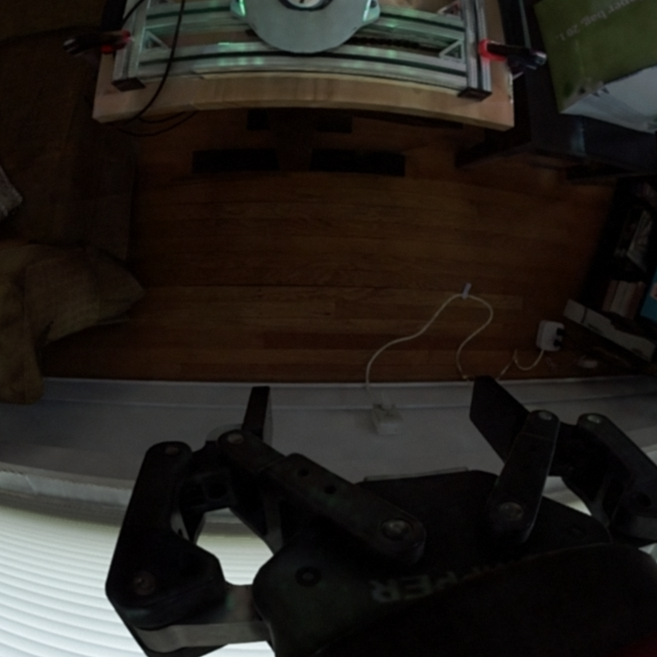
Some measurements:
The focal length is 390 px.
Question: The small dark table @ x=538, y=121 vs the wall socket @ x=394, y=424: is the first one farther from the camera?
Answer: No.

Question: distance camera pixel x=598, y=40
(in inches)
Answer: 20.0 inches.

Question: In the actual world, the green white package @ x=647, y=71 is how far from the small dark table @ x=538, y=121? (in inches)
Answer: 12.1 inches.

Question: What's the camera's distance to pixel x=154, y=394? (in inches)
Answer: 45.9 inches.

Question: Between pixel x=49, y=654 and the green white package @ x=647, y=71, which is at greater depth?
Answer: The green white package @ x=647, y=71.

